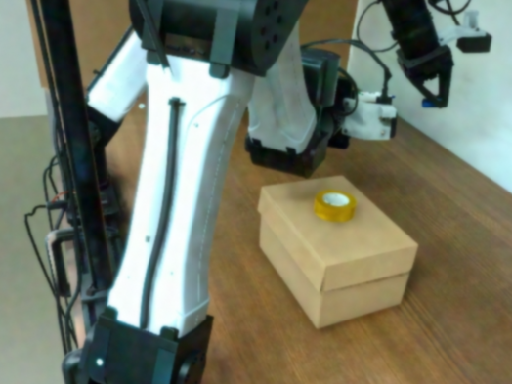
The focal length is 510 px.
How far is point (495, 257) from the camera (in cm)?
83.0
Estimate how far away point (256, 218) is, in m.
0.841
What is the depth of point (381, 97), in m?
0.708
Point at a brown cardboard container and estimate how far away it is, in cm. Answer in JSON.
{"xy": [295, 239], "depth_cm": 64.4}
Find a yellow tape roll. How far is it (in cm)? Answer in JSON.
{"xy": [337, 204], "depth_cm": 69.8}
